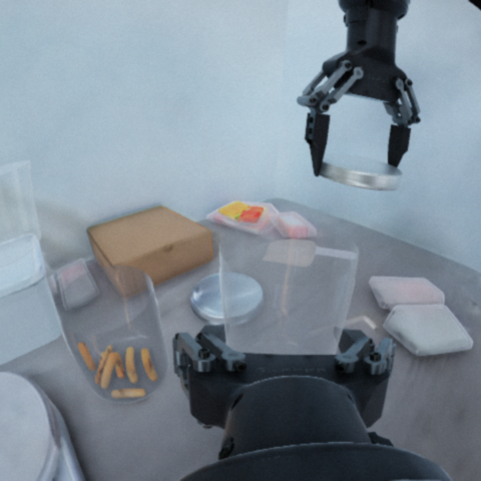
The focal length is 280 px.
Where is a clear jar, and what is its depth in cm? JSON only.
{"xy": [272, 307], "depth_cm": 14.2}
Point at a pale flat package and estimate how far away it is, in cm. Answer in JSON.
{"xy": [432, 321], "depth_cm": 30.3}
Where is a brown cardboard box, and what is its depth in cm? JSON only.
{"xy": [166, 239], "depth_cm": 36.5}
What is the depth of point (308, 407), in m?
0.065
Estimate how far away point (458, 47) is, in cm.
34.3
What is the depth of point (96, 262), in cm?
39.3
